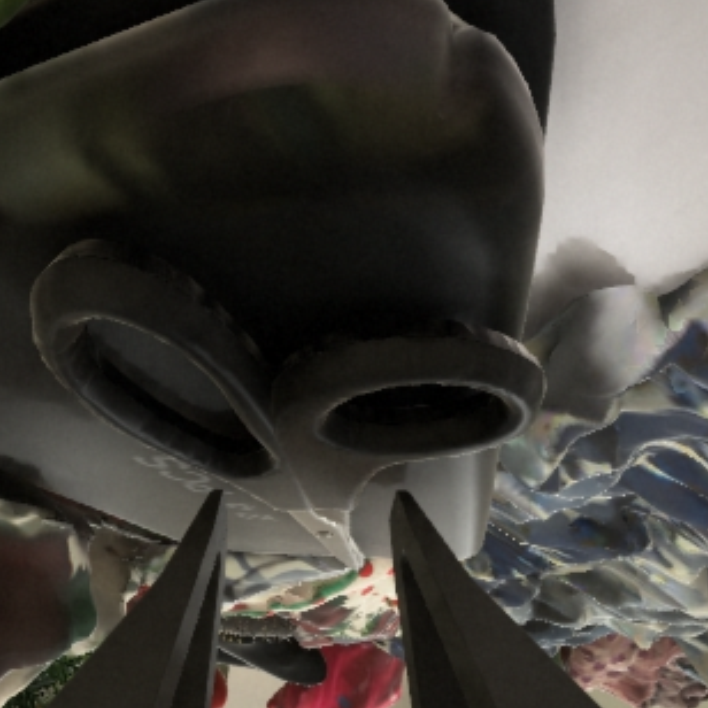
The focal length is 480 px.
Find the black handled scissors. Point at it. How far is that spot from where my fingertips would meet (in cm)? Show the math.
Where the fingertips would meet: at (309, 503), depth: about 13.0 cm
Black handled scissors: at (297, 433), depth: about 7.9 cm
Ahead = object depth - fingertip depth = 7.9 - 13.0 = -5.1 cm
Right of the fingertips: about -0.4 cm
Down from the fingertips: about -2.1 cm
Distance = sqrt(ahead^2 + right^2 + down^2) = sqrt((-5.1)^2 + (-0.4)^2 + (-2.1)^2) = 5.5 cm
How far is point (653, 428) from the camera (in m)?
0.155
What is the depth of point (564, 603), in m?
0.351
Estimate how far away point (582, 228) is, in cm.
10.4
